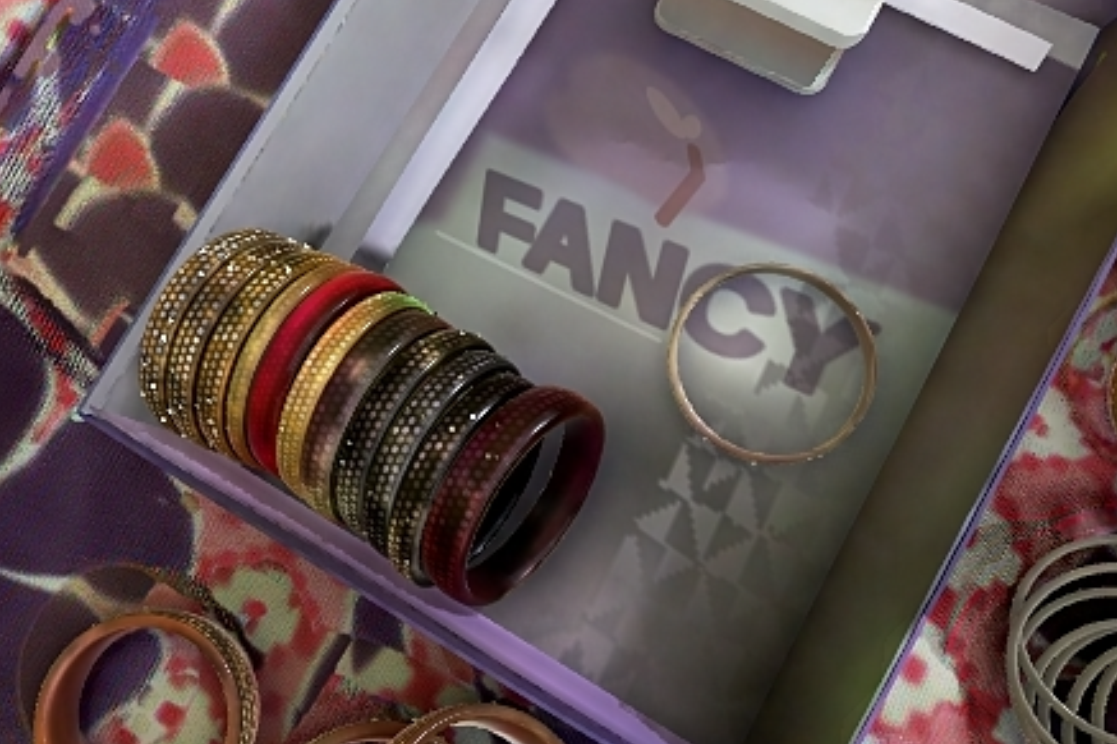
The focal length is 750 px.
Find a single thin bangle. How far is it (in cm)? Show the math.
Pixel: (673, 361)
Endpoints: (697, 290), (845, 438)
Span in pixels = sqrt((845 - 697)^2 + (438 - 290)^2) = 209 px
Physical span: about 6.6 cm
Depth = focal length * physical span / span in pixels = 750 * 6.6 / 209 = 23.7 cm
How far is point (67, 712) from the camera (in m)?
0.236
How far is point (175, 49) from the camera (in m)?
0.273
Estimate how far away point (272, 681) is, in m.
0.241
